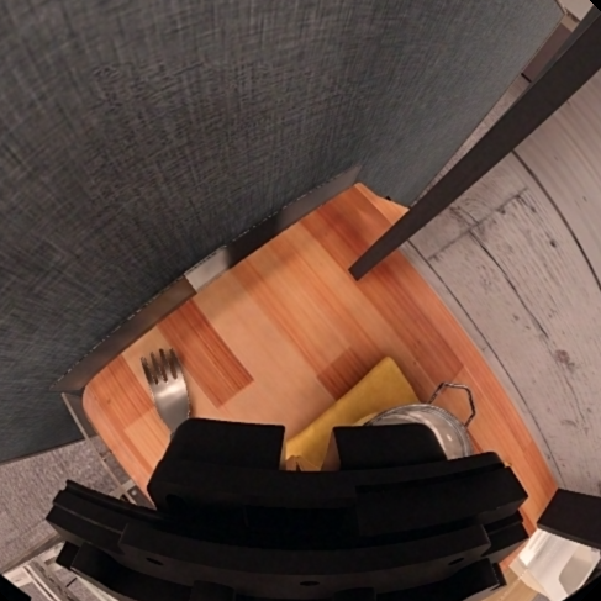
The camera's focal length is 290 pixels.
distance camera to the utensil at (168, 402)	16 cm
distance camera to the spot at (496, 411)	19 cm
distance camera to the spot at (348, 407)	17 cm
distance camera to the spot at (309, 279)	19 cm
